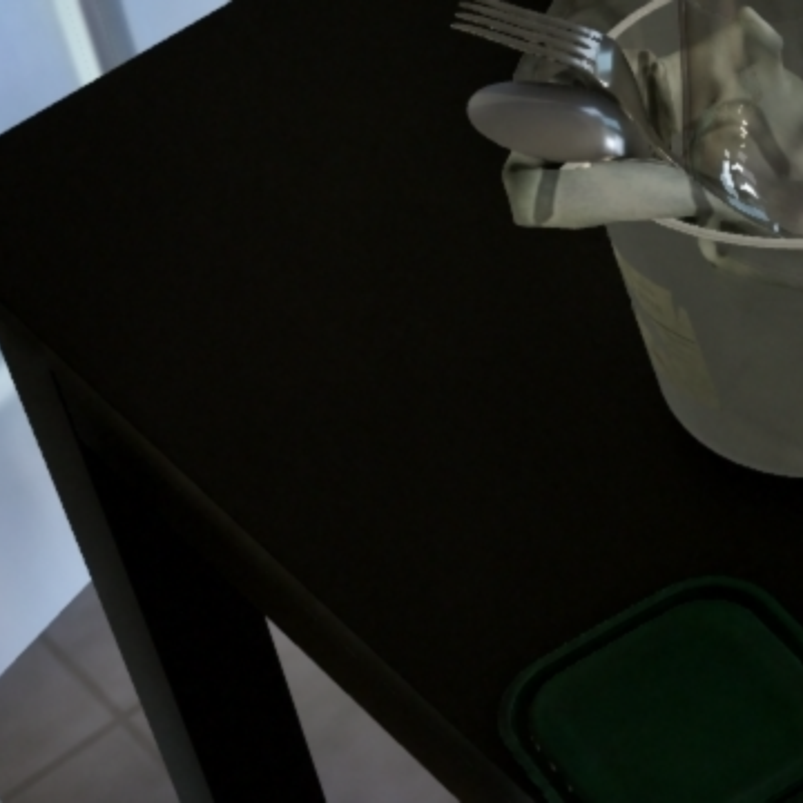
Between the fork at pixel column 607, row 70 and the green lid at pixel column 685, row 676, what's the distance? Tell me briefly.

My estimate is 0.184 m.

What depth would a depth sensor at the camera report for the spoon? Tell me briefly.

0.807 m or so.

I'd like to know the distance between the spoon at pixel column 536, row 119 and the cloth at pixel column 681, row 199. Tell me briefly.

About 0.052 m, straight-line.

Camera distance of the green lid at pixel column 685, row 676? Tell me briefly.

The depth is 0.827 m.

